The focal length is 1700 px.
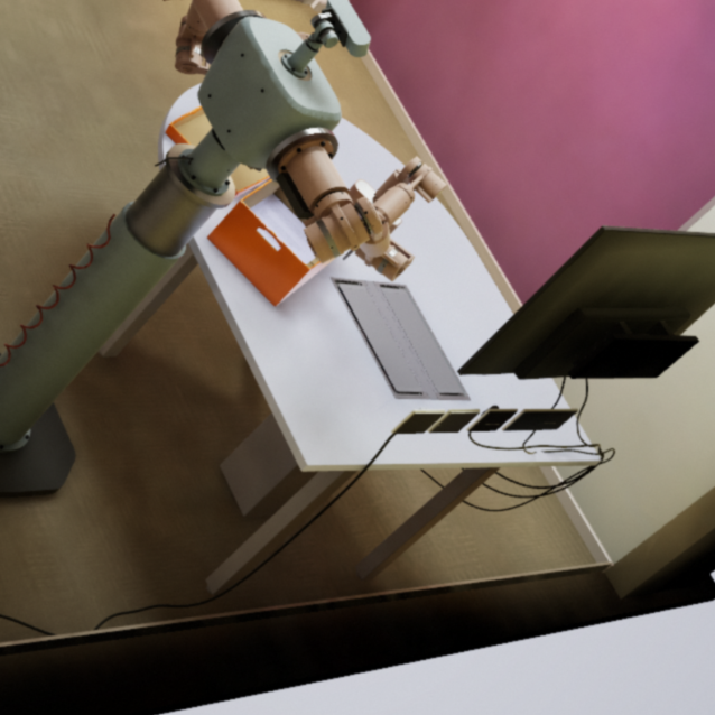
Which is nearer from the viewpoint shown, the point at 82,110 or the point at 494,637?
the point at 494,637

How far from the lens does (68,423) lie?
4631 millimetres

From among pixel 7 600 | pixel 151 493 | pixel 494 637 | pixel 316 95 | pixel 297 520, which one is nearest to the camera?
pixel 316 95

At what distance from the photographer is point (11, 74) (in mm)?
5506

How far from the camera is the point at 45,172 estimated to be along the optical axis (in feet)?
17.347

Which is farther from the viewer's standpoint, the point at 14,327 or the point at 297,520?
the point at 14,327

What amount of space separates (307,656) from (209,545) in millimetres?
406

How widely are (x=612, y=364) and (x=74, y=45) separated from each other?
2.561m

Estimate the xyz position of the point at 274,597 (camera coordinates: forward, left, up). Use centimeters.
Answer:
(471.7, 23.2, -66.6)

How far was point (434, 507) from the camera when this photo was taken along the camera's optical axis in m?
4.816

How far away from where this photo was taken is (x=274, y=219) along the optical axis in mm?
4505

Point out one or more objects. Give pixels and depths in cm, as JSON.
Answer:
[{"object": "wall switch plate", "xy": [425, 418], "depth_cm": 394.5}, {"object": "black tv screen", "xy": [618, 286], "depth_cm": 406.2}, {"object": "wall power socket", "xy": [529, 421], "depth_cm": 428.6}, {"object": "cable cover", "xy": [425, 353], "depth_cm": 458.3}, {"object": "grey cable grommet panel", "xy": [400, 336], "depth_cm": 455.9}]

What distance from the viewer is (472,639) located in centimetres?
517.5

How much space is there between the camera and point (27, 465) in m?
4.369

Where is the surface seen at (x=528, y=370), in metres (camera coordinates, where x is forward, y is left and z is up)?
(4.132, -0.415, -0.031)

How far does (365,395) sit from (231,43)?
1019 millimetres

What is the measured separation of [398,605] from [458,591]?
30.2 centimetres

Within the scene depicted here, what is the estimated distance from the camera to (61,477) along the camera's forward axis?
14.498 feet
